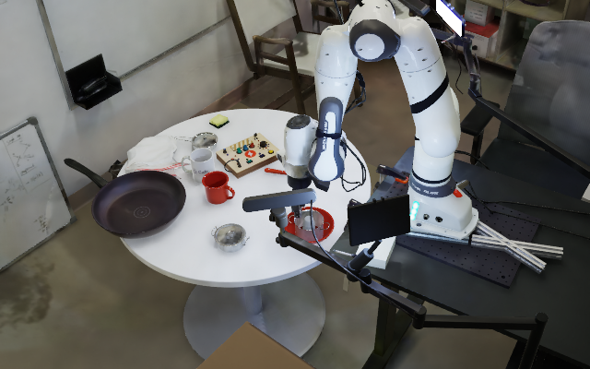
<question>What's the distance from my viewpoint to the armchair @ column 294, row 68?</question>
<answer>3.41 m</answer>
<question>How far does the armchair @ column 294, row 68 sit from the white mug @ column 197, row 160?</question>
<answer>1.16 m</answer>
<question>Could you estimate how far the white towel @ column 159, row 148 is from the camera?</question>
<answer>2.52 m</answer>
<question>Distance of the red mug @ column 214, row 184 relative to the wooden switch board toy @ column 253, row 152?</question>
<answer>0.21 m</answer>
